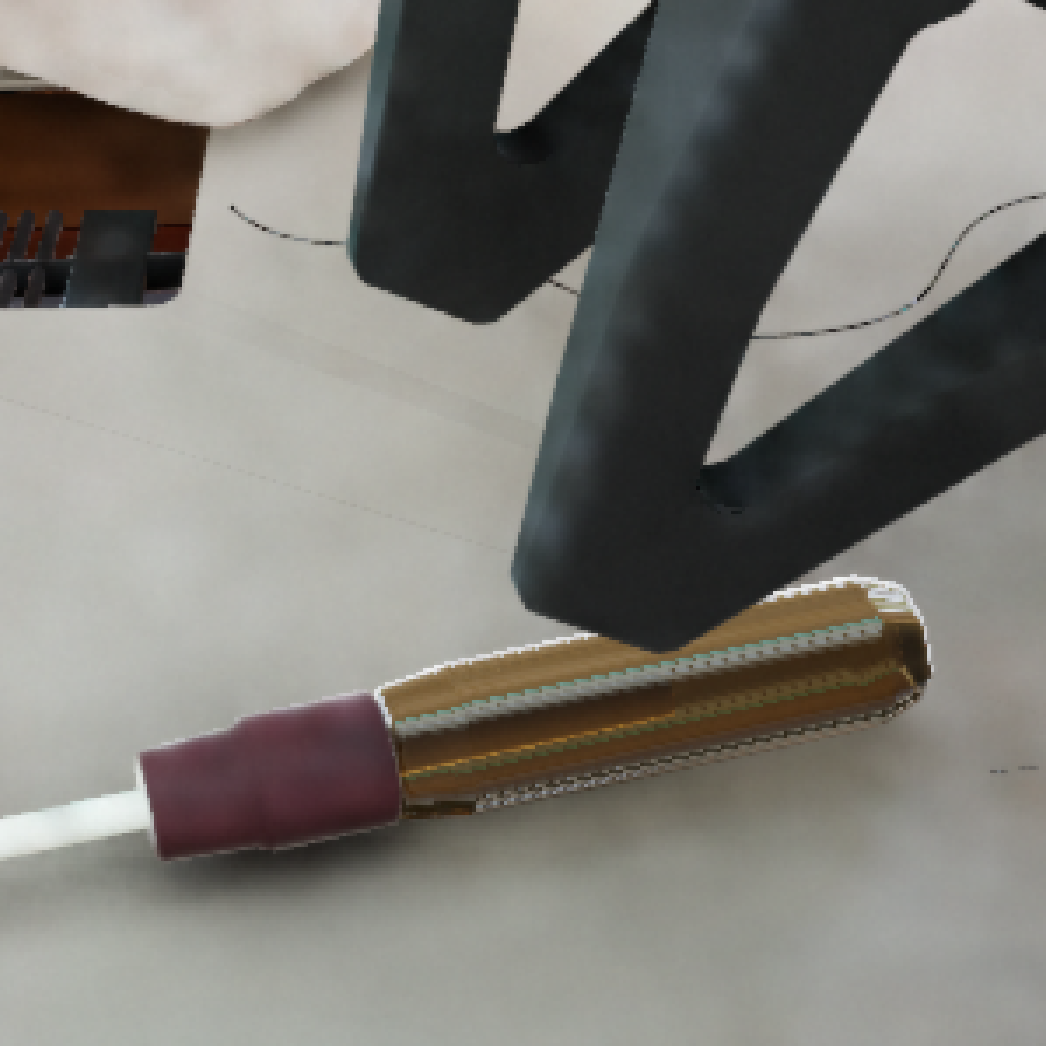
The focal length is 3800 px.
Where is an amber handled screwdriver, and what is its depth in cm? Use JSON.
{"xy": [509, 757], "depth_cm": 30.4}
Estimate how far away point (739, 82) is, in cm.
23.9
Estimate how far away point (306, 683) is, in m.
0.327
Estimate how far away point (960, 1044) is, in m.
0.286
